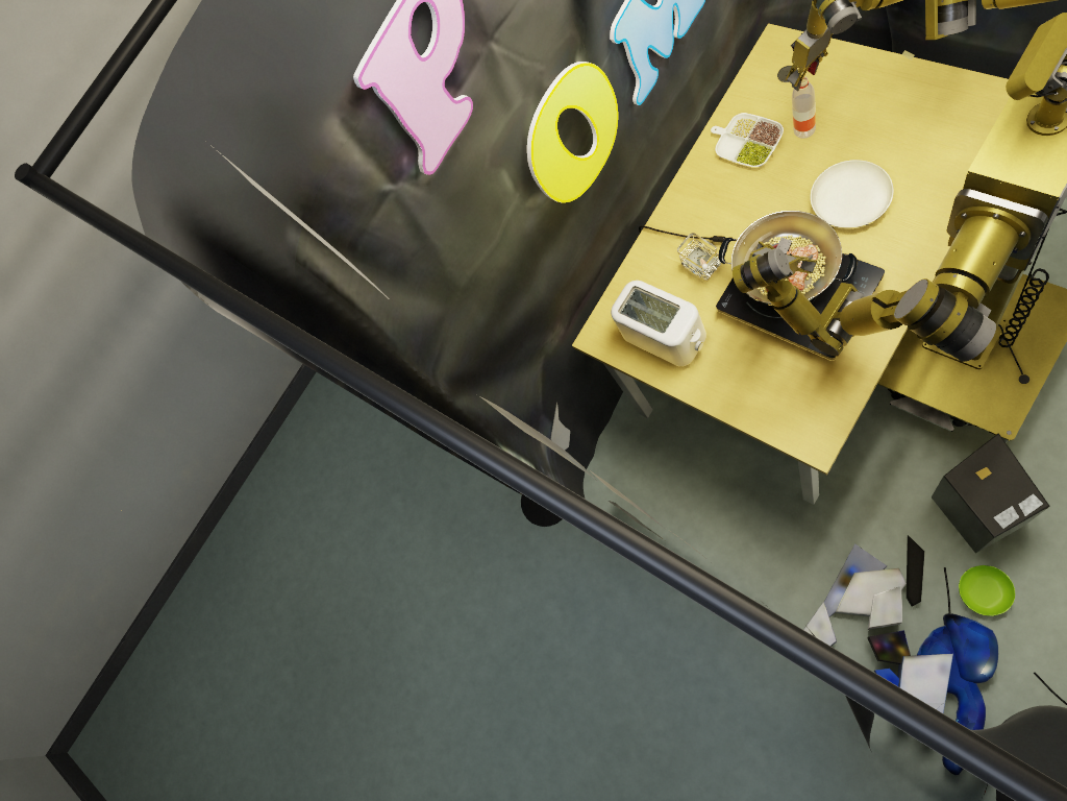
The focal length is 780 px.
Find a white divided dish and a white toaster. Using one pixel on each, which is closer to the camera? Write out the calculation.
White divided dish: pixel (734, 147), depth ~ 234.6 cm
White toaster: pixel (669, 319), depth ~ 207.5 cm
Comparison: 207.5 < 234.6
Closer: white toaster
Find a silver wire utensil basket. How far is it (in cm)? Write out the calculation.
Location: (696, 270)
Opposite edges: (680, 244), (718, 269)
Size in pixels = sqrt((718 - 680)**2 + (269 - 244)**2) = 45 px
Actual size ~ 13.3 cm
Depth = focal length * actual size / size in pixels = 780 * 13.3 / 45 = 230.5 cm
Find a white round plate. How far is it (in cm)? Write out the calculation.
Location: (846, 189)
Opposite edges: (826, 169), (877, 219)
Size in pixels = sqrt((877 - 826)**2 + (219 - 169)**2) = 71 px
Actual size ~ 20.5 cm
Depth = focal length * actual size / size in pixels = 780 * 20.5 / 71 = 225.2 cm
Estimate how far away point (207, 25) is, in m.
1.10
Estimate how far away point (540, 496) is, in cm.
65.9
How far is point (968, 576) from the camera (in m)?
2.42
